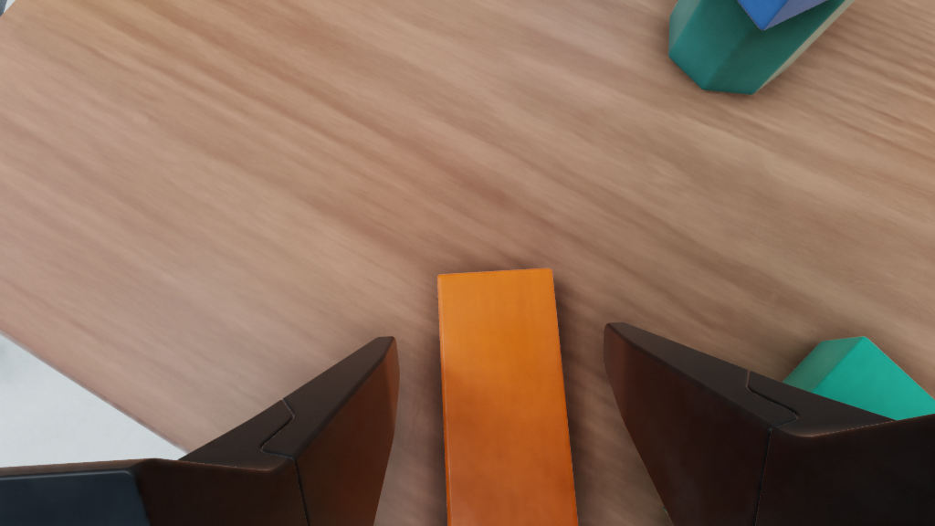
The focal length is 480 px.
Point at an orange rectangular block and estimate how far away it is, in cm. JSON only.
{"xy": [512, 481], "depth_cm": 10.2}
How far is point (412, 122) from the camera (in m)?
0.141
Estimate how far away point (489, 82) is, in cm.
14.3
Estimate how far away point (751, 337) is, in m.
0.124
